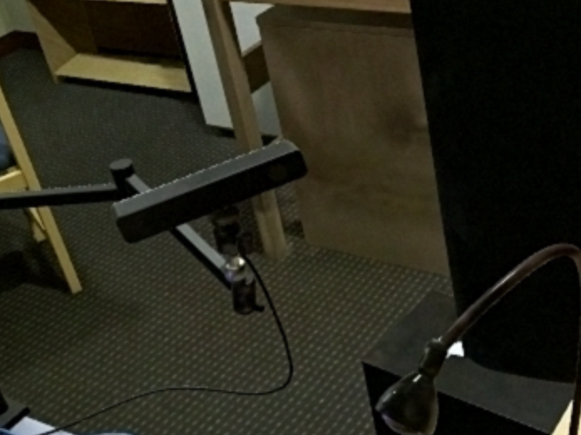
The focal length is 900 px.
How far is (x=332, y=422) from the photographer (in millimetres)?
2093

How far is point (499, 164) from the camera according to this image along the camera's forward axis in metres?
0.694

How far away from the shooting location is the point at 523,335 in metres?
0.805

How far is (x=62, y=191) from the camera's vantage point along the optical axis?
98.4cm

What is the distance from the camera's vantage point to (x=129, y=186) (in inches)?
37.25

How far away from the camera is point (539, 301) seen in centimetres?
76.7

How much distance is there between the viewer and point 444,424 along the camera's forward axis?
1.507 m

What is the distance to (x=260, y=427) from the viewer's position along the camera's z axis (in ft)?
6.983

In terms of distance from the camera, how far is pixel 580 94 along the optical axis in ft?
2.084
